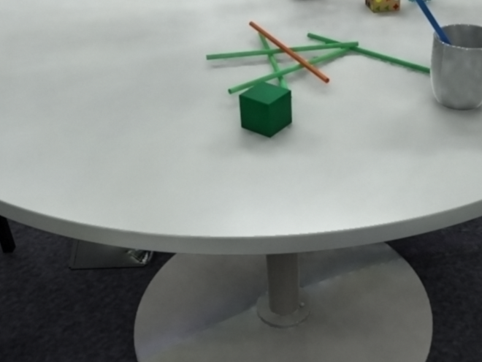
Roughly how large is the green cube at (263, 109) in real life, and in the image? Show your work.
True span: about 6.8 cm
Edge pixels: (239, 110), (291, 108)
Span in the image = sqrt((291 - 239)^2 + (110 - 108)^2) = 52 px
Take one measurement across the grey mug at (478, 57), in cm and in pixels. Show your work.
True span: about 11.2 cm
Edge pixels: (478, 25), (478, 105)
Span in the image = 105 - 25 = 80 px
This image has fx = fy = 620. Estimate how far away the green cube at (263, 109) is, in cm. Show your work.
Distance = focal length * true span / span in the image = 620 * 6.8 / 52 = 81.1 cm
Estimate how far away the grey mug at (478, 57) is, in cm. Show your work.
Distance = focal length * true span / span in the image = 620 * 11.2 / 80 = 86.8 cm
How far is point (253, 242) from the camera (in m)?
0.632
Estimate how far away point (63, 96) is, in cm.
89.3
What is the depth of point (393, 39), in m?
1.067
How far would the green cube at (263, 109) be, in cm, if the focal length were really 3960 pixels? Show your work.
Distance = focal length * true span / span in the image = 3960 * 6.8 / 52 = 517.8 cm
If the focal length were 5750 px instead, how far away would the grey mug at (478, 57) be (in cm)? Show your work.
Distance = focal length * true span / span in the image = 5750 * 11.2 / 80 = 805.0 cm
